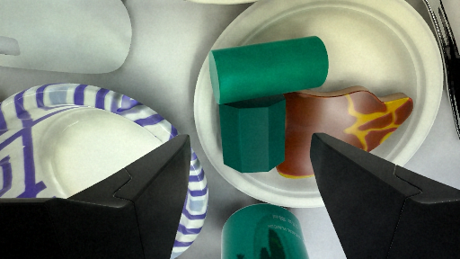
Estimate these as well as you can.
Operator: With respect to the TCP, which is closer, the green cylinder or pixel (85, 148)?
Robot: The green cylinder
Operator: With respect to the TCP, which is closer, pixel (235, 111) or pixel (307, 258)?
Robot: Pixel (235, 111)
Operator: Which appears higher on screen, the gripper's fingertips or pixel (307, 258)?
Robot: The gripper's fingertips
